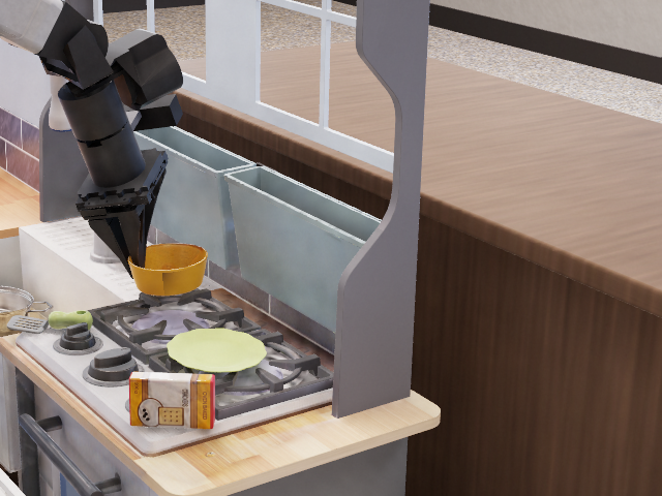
The distance from the camera to point x=372, y=207 is 1.50 meters.
The estimated depth of the orange container at x=168, y=260 from the camera is 1.41 meters.
The distance from the camera to point x=420, y=374 is 1.48 meters.
Straight-line distance, the orange container at x=168, y=260 to the stove knob at x=99, y=365: 0.19 meters.
Point x=237, y=388 and point x=318, y=483 are 0.12 meters apart.
The distance between the lens and the green plate at x=220, y=349 is 1.28 meters.
